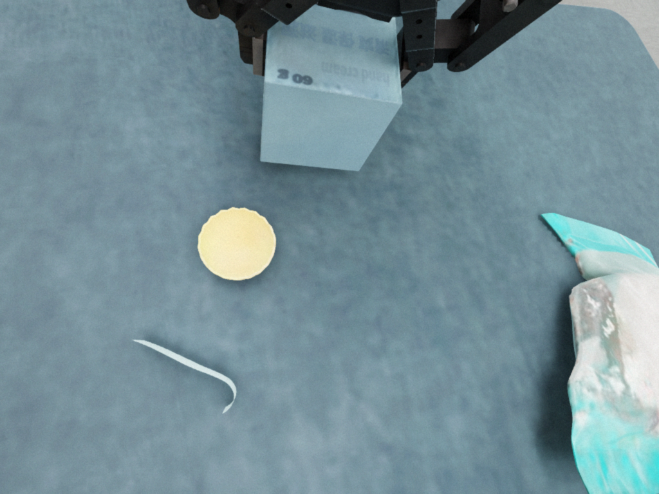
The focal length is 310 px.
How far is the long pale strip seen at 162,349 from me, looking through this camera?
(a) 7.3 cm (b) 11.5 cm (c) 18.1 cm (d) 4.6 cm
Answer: c
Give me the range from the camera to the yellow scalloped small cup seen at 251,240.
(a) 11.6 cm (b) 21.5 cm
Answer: b
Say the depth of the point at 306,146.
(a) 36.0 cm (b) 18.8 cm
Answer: b
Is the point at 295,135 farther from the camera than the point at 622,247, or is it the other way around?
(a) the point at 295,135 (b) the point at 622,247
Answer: b
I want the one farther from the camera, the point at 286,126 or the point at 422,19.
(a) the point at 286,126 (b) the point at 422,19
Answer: a
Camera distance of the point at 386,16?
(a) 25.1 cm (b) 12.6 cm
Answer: b
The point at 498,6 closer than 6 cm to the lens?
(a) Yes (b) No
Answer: b
